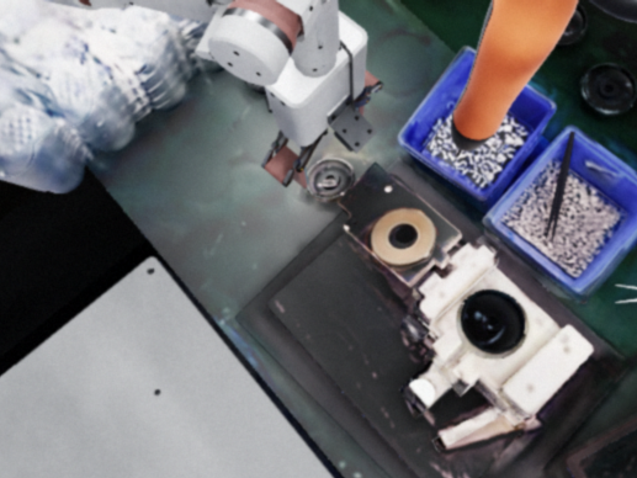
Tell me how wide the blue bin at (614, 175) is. 13.2 cm
